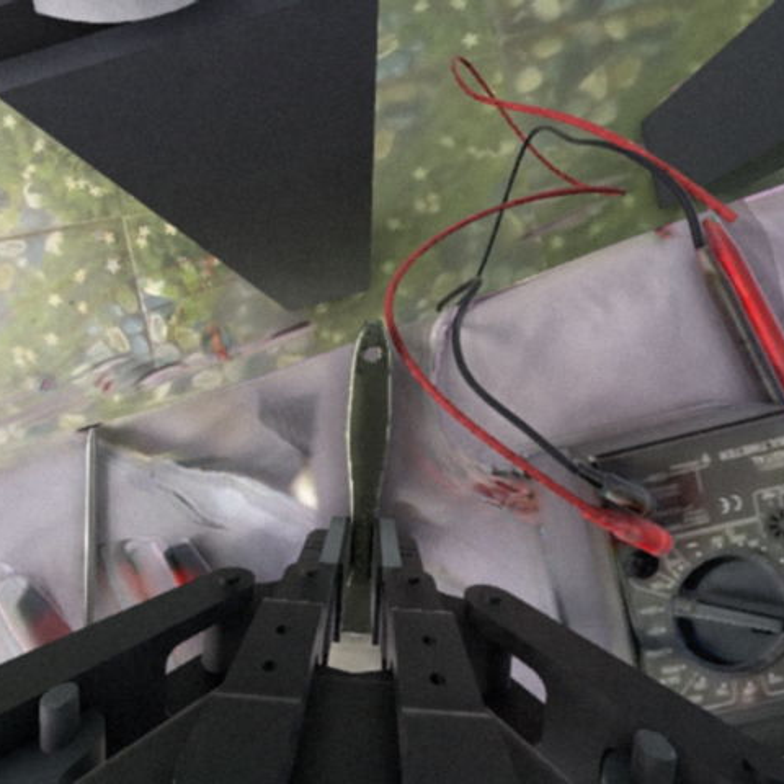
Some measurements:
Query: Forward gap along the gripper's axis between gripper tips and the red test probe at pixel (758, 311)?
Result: 1.1 cm
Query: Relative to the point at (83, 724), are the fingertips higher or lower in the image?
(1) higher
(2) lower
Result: (1) higher
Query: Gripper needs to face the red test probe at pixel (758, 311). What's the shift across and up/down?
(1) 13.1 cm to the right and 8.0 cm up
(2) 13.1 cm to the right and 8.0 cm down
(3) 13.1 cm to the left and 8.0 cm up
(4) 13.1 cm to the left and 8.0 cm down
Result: (1) 13.1 cm to the right and 8.0 cm up
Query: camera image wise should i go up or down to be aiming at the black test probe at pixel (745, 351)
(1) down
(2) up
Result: (2) up
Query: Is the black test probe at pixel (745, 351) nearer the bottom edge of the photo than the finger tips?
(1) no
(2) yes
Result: (1) no
